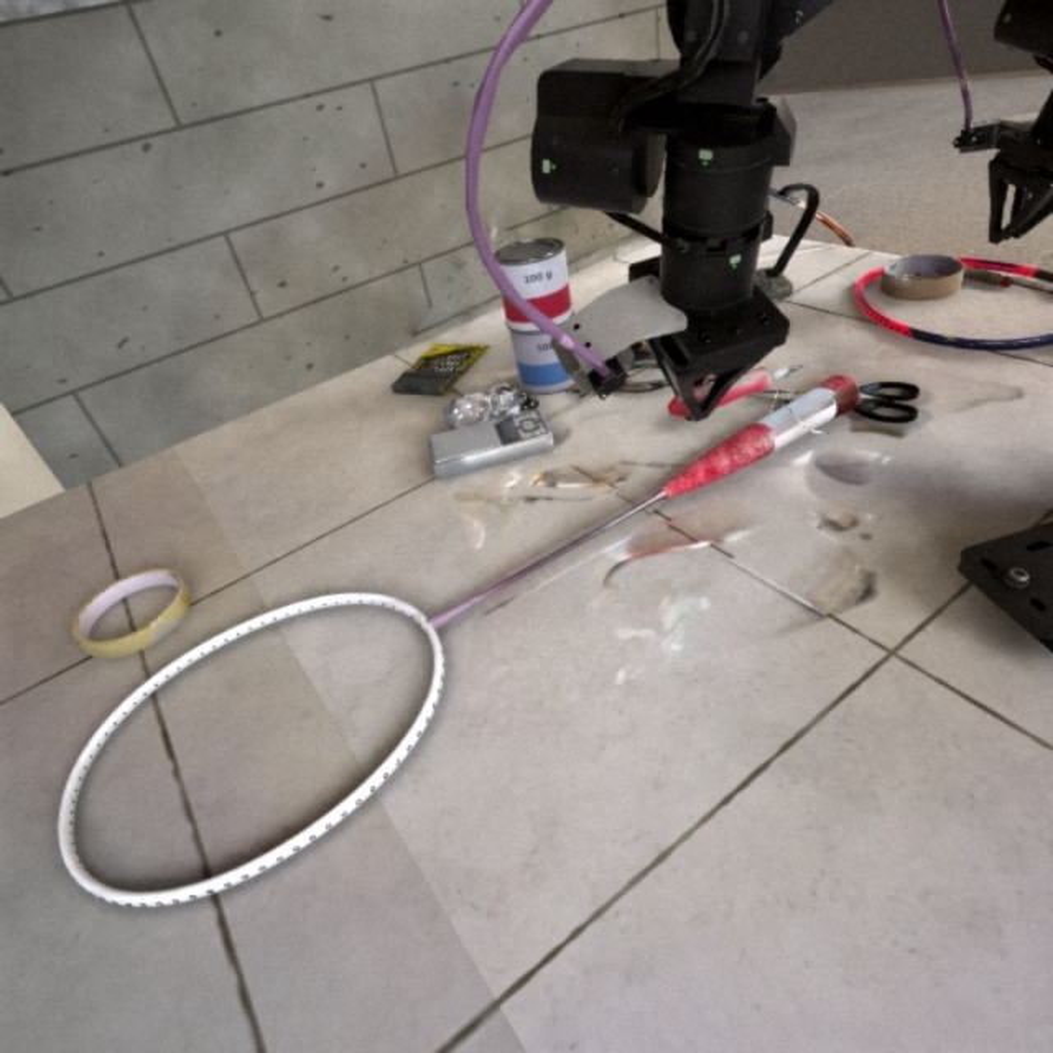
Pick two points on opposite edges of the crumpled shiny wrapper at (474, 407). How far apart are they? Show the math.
Actual size: about 9.3 cm
Edges: (444, 415), (531, 393)
Size in pixels = sqrt((531 - 444)^2 + (415 - 393)^2) = 90 px
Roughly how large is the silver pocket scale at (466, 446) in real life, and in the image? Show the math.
Actual size: about 11.7 cm
Edges: (431, 459), (549, 428)
Size in pixels = sqrt((549 - 431)^2 + (459 - 428)^2) = 122 px
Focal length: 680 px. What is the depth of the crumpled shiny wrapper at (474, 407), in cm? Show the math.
Distance = focal length * actual size / size in pixels = 680 * 9.3 / 90 = 70.3 cm
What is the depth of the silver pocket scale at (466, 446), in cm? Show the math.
Distance = focal length * actual size / size in pixels = 680 * 11.7 / 122 = 65.2 cm
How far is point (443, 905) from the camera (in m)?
0.341
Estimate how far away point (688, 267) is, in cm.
38.8
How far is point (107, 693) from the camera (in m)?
0.498
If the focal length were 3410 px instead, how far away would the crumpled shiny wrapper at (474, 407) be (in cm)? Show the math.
Distance = focal length * actual size / size in pixels = 3410 * 9.3 / 90 = 352.4 cm
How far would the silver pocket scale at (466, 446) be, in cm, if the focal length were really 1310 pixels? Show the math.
Distance = focal length * actual size / size in pixels = 1310 * 11.7 / 122 = 125.6 cm
